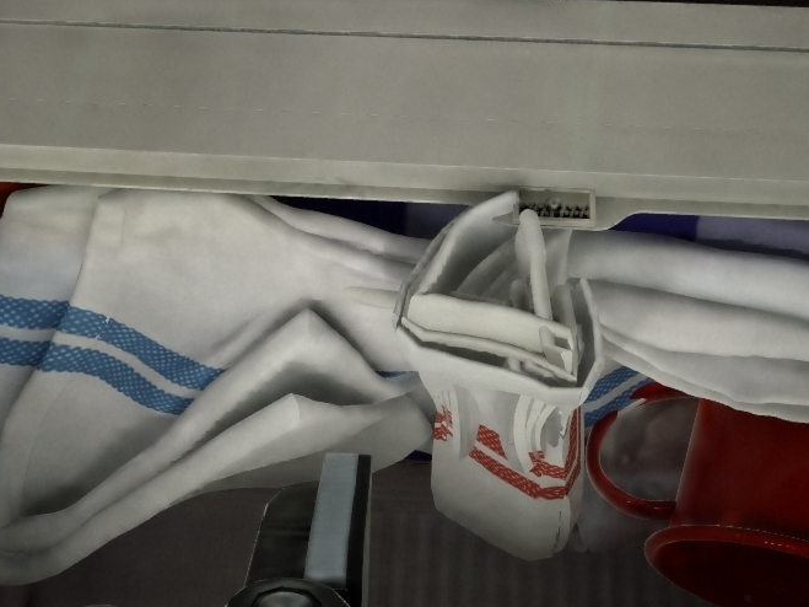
(1) Would the hand remain short of the surface at column 414, row 30 following a 50 cm forward move along its axis?
Solution: nope
(2) How far must the jaws travel forward to reach the level of the white tea towel at pixel column 524, row 497?
Solution: Only counting the approach direction, the white tea towel at pixel column 524, row 497 is forward of the fingertip plane by 18.5 cm.
(3) The surface at column 208, row 81: offset from the fingertips, in the hand frame?
Solution: The three-part move needed to put the fingertips on the surface at column 208, row 81 is 8.4 cm left, 4.9 cm up and 17.3 cm forward.
(4) Is the surface at column 414, row 30 on the left or right of the gripper as seen in the photo?
Solution: Relative to my fingers, the surface at column 414, row 30 is on my left.
